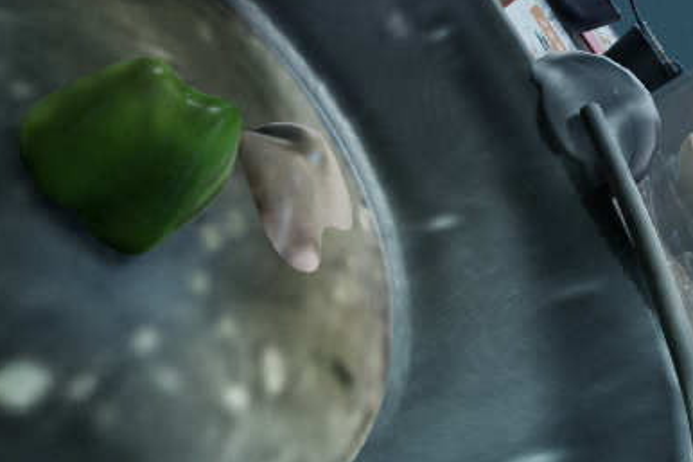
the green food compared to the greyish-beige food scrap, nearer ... The green food
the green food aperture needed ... 3 cm
